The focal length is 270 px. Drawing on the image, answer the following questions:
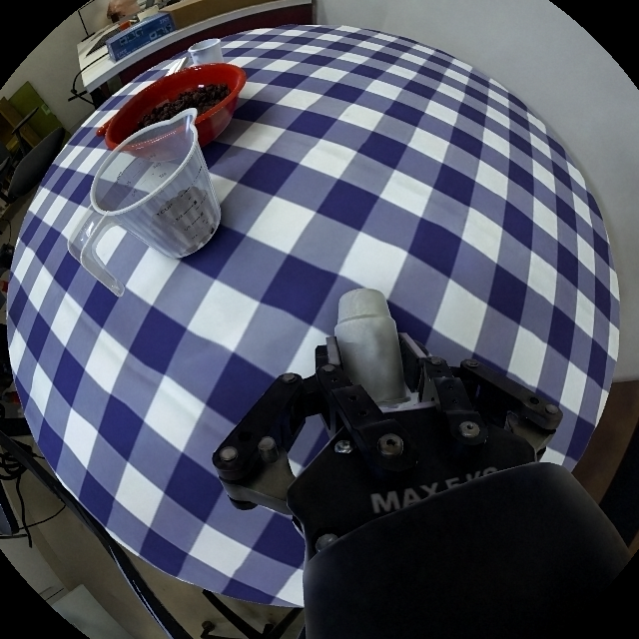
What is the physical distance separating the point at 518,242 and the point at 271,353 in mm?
255

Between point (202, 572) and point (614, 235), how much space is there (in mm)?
936

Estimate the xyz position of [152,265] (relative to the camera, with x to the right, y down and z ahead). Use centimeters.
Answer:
(-14.4, -4.7, 20.0)

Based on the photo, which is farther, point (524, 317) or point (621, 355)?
point (621, 355)

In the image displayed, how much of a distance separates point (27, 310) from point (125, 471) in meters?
0.235

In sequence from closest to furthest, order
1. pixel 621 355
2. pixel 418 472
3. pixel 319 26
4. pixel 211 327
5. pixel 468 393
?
pixel 418 472
pixel 468 393
pixel 211 327
pixel 319 26
pixel 621 355

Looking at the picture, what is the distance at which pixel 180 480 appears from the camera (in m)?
0.162

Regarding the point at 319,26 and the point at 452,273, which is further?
the point at 319,26

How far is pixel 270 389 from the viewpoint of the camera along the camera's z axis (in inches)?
4.24

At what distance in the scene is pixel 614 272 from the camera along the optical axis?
0.212 m

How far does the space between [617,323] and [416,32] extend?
0.809 m

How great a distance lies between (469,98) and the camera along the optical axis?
0.271m

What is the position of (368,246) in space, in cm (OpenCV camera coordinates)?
(3.9, -5.8, 20.5)

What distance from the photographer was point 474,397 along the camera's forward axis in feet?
0.393

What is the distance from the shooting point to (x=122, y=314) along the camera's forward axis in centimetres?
19.0

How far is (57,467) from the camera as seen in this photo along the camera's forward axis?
0.152 metres

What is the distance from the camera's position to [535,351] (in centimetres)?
18.8
